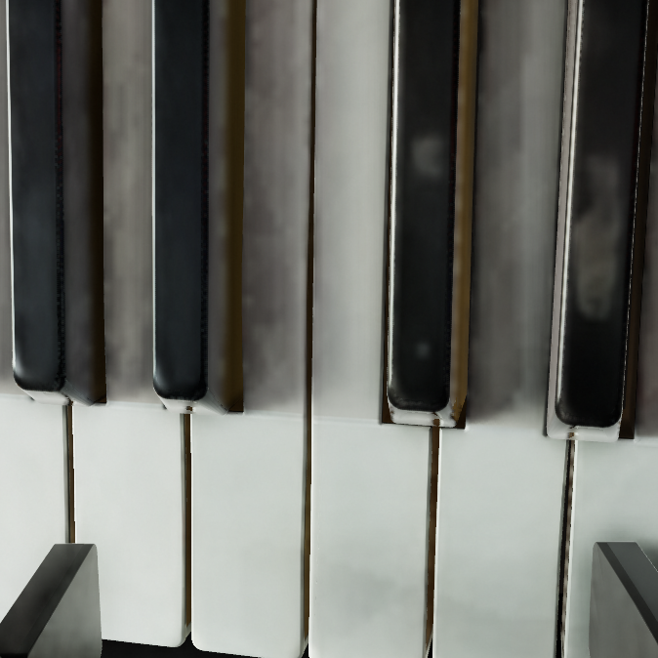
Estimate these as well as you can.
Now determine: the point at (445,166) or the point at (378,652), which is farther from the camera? point at (378,652)
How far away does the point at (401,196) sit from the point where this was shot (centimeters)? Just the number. 16.0
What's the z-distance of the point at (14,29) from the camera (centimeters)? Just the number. 17.0
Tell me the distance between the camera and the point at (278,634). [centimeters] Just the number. 18.9
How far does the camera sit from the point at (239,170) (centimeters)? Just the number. 18.2
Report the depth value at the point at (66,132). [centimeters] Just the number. 17.3
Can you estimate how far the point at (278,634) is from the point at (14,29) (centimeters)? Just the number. 12.0
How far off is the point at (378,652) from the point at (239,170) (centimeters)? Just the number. 9.3
